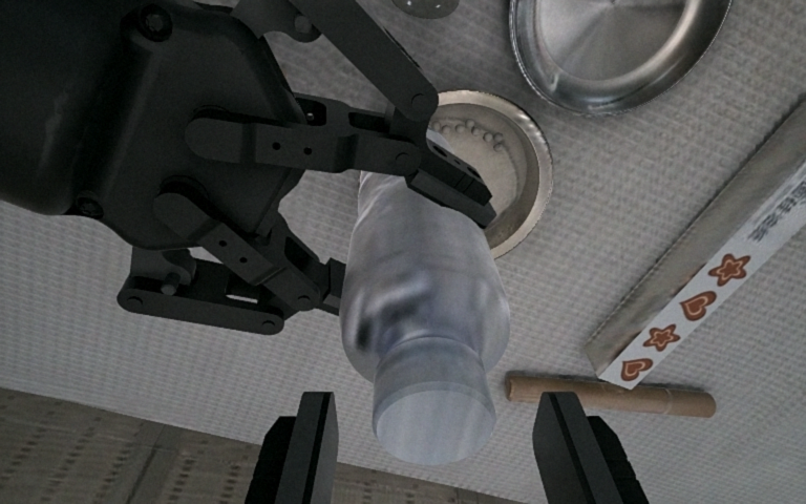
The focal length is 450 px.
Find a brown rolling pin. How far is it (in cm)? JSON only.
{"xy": [512, 392], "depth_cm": 45.8}
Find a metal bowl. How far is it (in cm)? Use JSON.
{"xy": [504, 234], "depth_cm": 35.0}
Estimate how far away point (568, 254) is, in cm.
40.0
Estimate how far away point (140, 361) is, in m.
0.46
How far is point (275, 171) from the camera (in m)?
0.14
